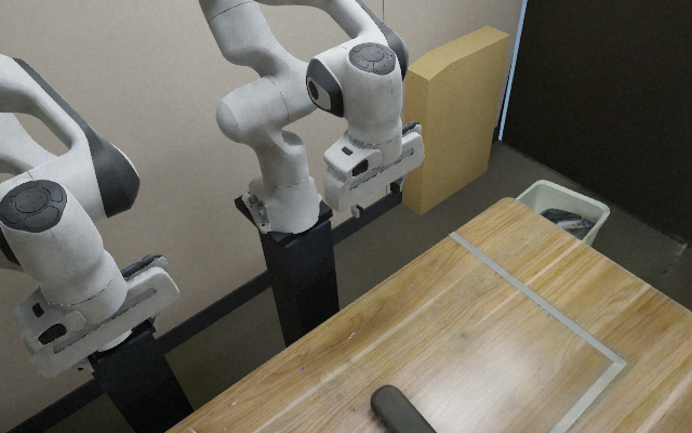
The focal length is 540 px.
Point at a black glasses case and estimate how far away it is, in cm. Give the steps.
Pixel: (403, 411)
Edges: (386, 428), (412, 405)
Span in pixels = sqrt((412 - 386)^2 + (428 - 405)^2) = 35 px
Physical span ≈ 6.4 cm
Distance = focal length * physical span / span in pixels = 540 * 6.4 / 35 = 98.7 cm
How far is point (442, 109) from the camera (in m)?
2.26
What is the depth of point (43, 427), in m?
1.92
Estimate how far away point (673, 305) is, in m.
1.16
